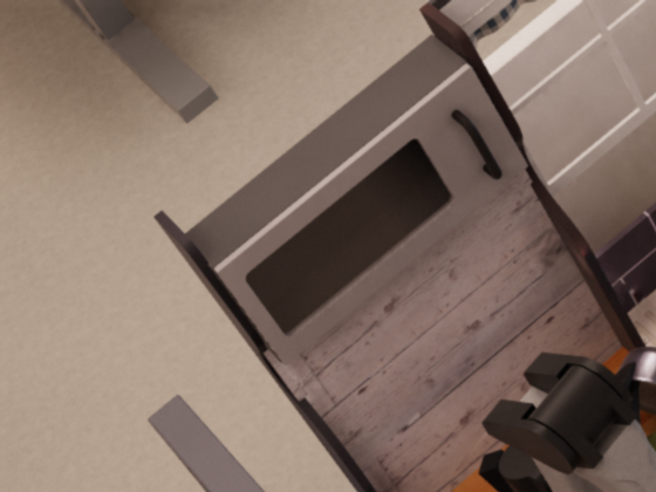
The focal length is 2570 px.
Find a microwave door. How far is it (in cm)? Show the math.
Position in the image: (339, 244)
Edges: (249, 317), (498, 114)
Apparent size = sqrt((498 - 249)**2 + (317 - 114)**2) = 321 px
True size ~ 32.1 cm
Depth = focal length * true size / apparent size = 2570 * 32.1 / 321 = 257.0 cm
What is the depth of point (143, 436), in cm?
390.8
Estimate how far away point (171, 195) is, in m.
4.245
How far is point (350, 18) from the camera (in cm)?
435.4
